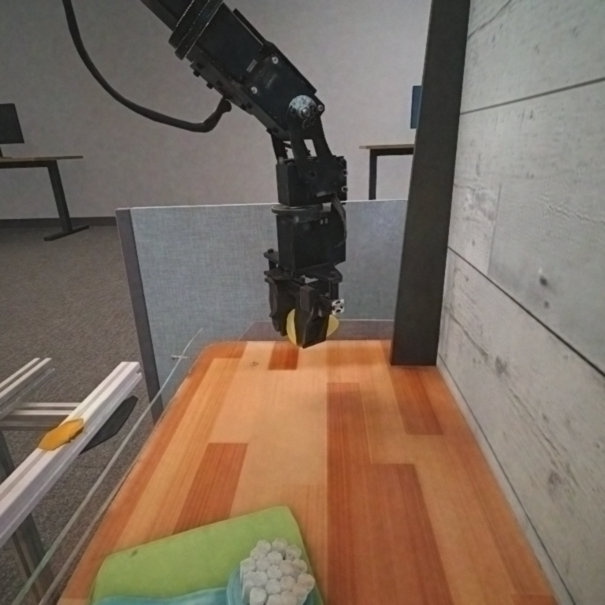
Q: At what distance from the camera does point 332,180 appear? Answer in cm.
A: 28.3 centimeters.
Q: At what distance from the camera does point 84,53 appear? Answer in cm.
A: 23.6 centimeters.
Q: At what distance from the camera does point 303,407 appear? Answer in cm.
A: 34.3 centimeters.
Q: At what distance from the camera does point 290,225 appear? Answer in cm.
A: 29.2 centimeters.
